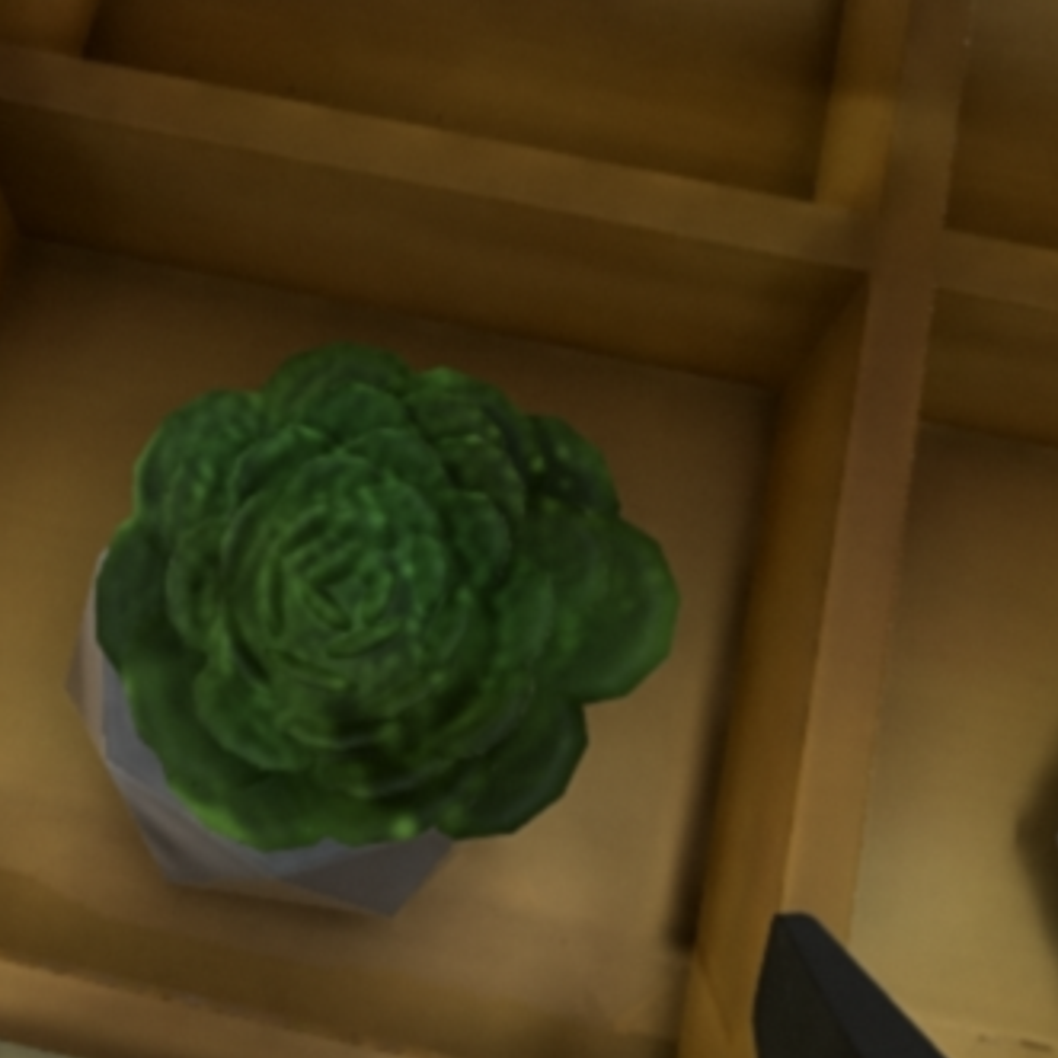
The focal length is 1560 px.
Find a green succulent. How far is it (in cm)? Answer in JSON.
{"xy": [401, 592], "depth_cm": 18.1}
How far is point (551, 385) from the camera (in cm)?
24.5
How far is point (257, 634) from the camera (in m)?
0.182
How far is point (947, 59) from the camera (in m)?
0.212
